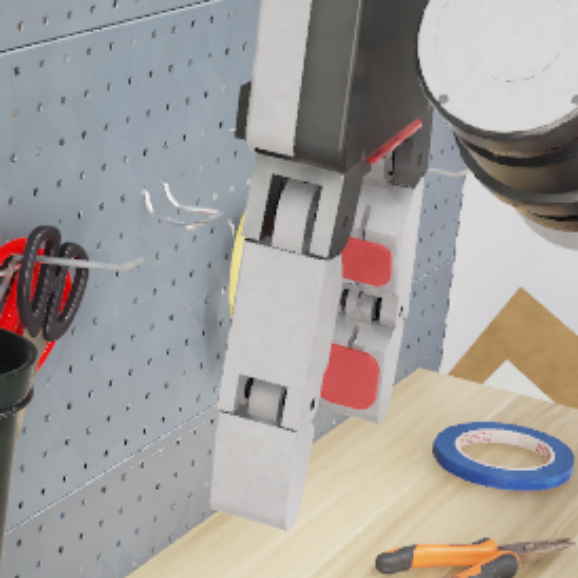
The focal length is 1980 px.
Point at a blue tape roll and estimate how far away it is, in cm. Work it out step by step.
Position in the image: (511, 433)
Endpoints: (432, 450), (573, 461)
Span in pixels = √((573 - 432)² + (461 - 450)²) = 141 px
Real span ≈ 11.6 cm
Depth = focal length · real span / span in pixels = 1980 · 11.6 / 141 = 162.9 cm
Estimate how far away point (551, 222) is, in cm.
75.4
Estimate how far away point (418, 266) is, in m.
1.762
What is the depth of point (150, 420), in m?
1.354
